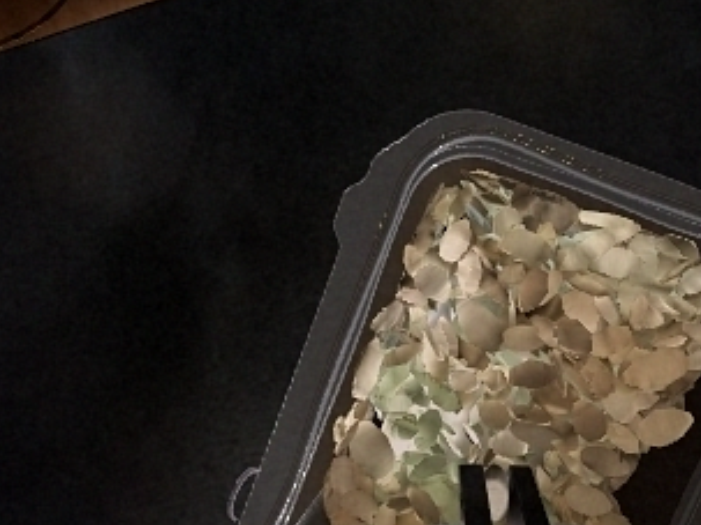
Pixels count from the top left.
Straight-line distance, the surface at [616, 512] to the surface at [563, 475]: 2.1 cm.
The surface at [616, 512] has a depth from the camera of 20.6 cm.
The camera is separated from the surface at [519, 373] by 19.8 cm.
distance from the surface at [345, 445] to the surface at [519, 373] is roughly 6.8 cm
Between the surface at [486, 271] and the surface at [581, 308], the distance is 3.4 cm.
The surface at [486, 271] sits 20.7 cm from the camera.
